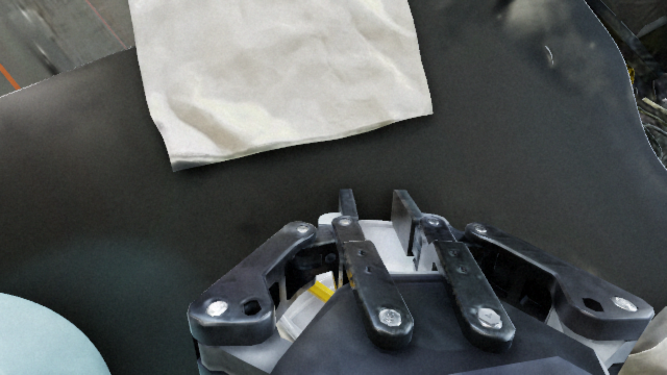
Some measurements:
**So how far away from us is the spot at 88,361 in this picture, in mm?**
Approximately 132 mm

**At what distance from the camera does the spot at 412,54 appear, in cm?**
Approximately 17.8 cm

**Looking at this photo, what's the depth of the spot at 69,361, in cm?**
Approximately 12.3 cm

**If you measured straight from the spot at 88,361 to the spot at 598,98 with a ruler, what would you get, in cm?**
Approximately 32.1 cm

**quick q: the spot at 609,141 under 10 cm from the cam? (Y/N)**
N

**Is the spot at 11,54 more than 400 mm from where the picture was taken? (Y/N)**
Y

